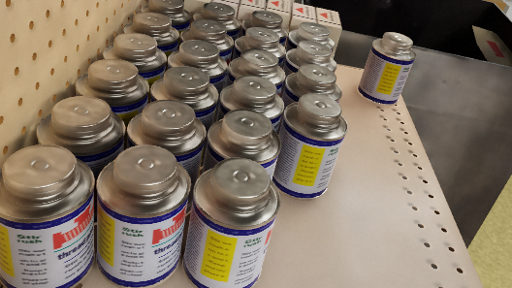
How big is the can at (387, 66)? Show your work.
Real size ~ 11.0 cm
Endpoints: (373, 102), (400, 34)
Apparent size = sqrt((400 - 373)**2 + (102 - 34)**2) = 73 px
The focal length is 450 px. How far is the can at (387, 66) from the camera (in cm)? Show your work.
Depth = focal length * real size / apparent size = 450 * 11.0 / 73 = 67.8 cm
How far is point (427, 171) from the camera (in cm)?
55.9
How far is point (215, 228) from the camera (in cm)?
31.7
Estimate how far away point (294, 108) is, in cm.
46.5
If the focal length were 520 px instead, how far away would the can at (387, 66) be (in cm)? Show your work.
Depth = focal length * real size / apparent size = 520 * 11.0 / 73 = 78.4 cm
